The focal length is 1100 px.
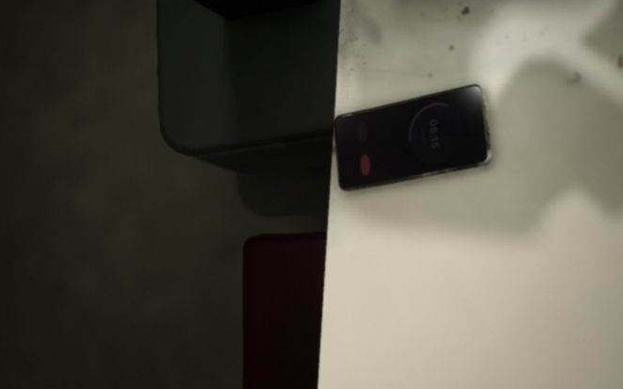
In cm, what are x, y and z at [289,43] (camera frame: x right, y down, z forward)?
(-3.5, -24.0, 174.8)

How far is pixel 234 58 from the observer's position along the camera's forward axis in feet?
5.866

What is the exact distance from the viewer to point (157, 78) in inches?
72.79

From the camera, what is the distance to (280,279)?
1552 millimetres

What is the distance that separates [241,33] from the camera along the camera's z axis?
5.868 ft

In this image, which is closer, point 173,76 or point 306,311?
point 306,311

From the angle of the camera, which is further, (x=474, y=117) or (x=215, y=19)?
(x=215, y=19)

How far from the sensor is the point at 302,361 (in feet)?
4.988

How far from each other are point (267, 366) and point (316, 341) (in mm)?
84

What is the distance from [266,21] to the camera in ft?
5.814

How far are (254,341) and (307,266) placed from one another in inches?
5.24

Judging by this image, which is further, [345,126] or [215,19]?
[215,19]

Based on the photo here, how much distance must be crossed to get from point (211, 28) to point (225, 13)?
0.056 m

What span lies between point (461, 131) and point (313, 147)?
0.682 metres

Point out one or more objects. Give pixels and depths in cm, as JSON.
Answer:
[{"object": "phone", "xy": [404, 153], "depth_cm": 114.3}]

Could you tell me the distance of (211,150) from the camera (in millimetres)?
1791

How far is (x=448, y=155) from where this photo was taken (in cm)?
112.3

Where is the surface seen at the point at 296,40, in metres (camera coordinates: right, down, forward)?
(-0.024, -0.246, 1.744)
